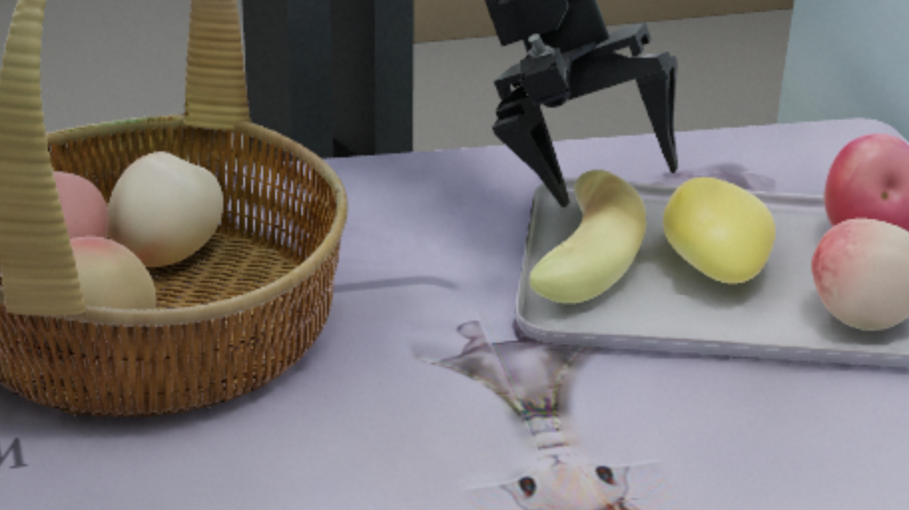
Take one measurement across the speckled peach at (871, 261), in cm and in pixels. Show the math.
Physical size ≈ 7.2 cm
Opposite edges: (850, 326), (884, 223)
Size in pixels = √((884 - 850)² + (326 - 223)²) = 108 px
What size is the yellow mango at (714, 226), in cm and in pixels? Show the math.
Physical size ≈ 8.1 cm
Opposite edges: (667, 203), (769, 254)
Size in pixels = √((769 - 667)² + (254 - 203)²) = 114 px
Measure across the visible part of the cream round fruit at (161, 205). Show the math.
Physical size ≈ 7.2 cm
Opposite edges: (121, 173), (206, 242)
Size in pixels = √((206 - 121)² + (242 - 173)²) = 109 px
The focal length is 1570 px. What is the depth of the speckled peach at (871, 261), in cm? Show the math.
Distance = focal length · physical size / size in pixels = 1570 · 7.2 / 108 = 104.7 cm
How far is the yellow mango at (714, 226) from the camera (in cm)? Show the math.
Distance = focal length · physical size / size in pixels = 1570 · 8.1 / 114 = 111.6 cm
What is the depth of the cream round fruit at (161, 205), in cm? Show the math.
Distance = focal length · physical size / size in pixels = 1570 · 7.2 / 109 = 103.7 cm
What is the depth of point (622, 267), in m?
1.075
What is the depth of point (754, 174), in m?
1.263
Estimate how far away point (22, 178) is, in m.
0.827
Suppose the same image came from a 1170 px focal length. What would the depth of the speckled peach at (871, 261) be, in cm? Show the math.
Distance = focal length · physical size / size in pixels = 1170 · 7.2 / 108 = 78.0 cm
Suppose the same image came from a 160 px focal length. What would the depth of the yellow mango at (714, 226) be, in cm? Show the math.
Distance = focal length · physical size / size in pixels = 160 · 8.1 / 114 = 11.4 cm
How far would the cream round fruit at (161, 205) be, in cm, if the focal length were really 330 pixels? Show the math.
Distance = focal length · physical size / size in pixels = 330 · 7.2 / 109 = 21.8 cm
